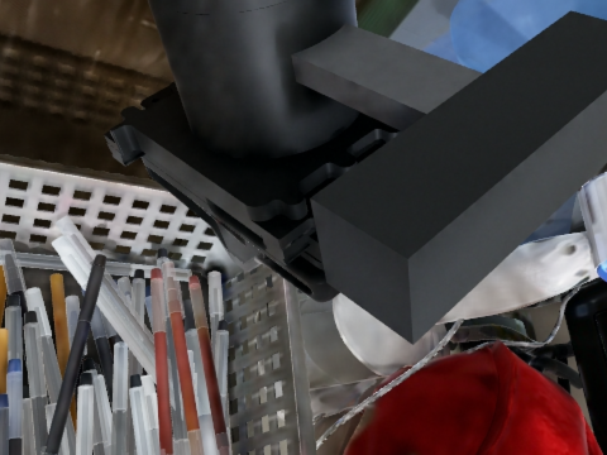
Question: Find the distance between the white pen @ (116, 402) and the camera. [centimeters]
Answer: around 36.2 cm

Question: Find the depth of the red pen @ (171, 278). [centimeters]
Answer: around 39.2 cm

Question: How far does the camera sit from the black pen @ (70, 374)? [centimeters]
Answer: around 34.1 cm

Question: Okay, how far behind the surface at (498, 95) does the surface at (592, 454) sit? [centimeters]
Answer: around 26.3 cm

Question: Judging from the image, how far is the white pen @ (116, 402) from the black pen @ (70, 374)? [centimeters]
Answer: around 3.4 cm

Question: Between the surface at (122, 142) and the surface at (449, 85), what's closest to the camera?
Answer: the surface at (449, 85)

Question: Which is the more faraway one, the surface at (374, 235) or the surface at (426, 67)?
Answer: the surface at (426, 67)

